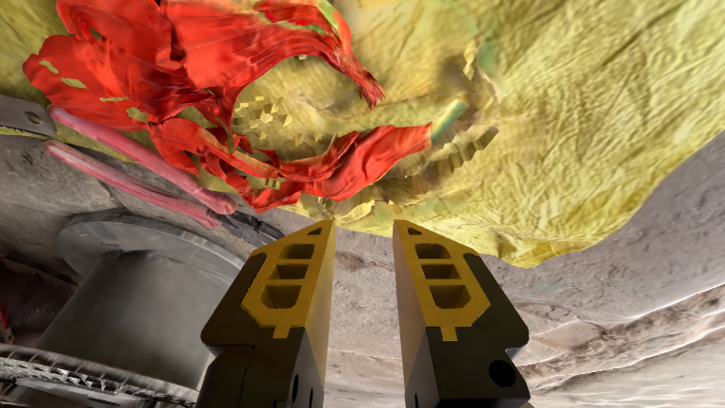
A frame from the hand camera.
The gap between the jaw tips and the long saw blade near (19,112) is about 24.5 cm.
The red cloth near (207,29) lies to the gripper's left.
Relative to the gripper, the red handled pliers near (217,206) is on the left.
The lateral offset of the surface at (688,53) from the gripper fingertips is 13.0 cm right.
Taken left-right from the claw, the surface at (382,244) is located 1.8 cm right.
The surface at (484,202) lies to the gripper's right.
